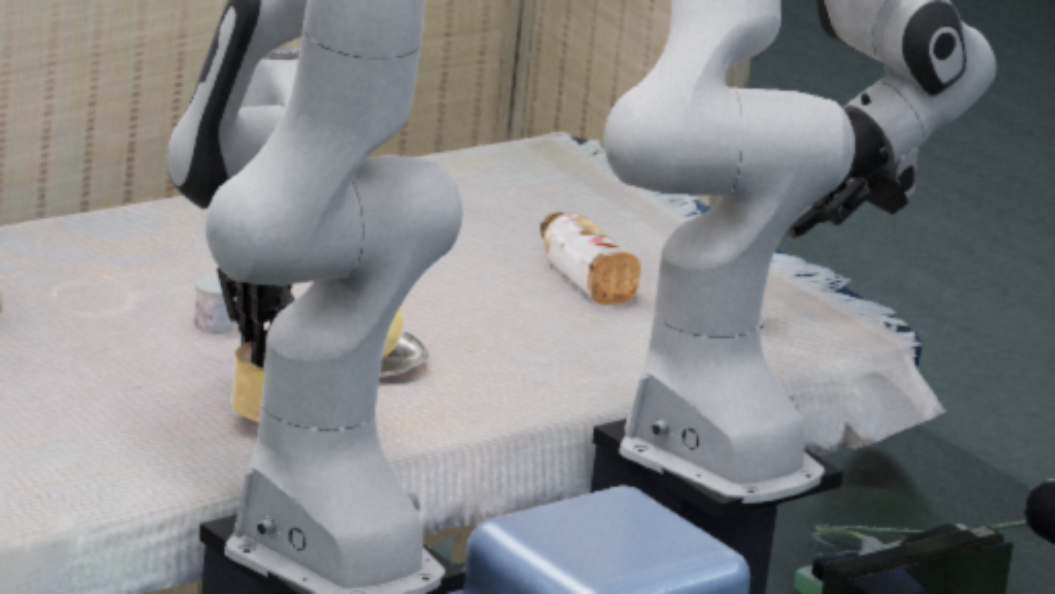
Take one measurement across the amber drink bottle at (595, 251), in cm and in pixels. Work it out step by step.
Physical span ~ 6.6 cm
Edge pixels: (572, 280), (609, 235)
Span in pixels = sqrt((609 - 572)**2 + (280 - 235)**2) = 58 px
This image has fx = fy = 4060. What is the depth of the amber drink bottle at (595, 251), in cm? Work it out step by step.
Distance = focal length * physical span / span in pixels = 4060 * 6.6 / 58 = 462.0 cm
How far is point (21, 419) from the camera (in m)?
4.15
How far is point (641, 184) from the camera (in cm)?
409.9
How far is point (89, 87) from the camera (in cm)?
479.3
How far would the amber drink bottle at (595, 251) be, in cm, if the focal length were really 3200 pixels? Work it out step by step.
Distance = focal length * physical span / span in pixels = 3200 * 6.6 / 58 = 364.1 cm
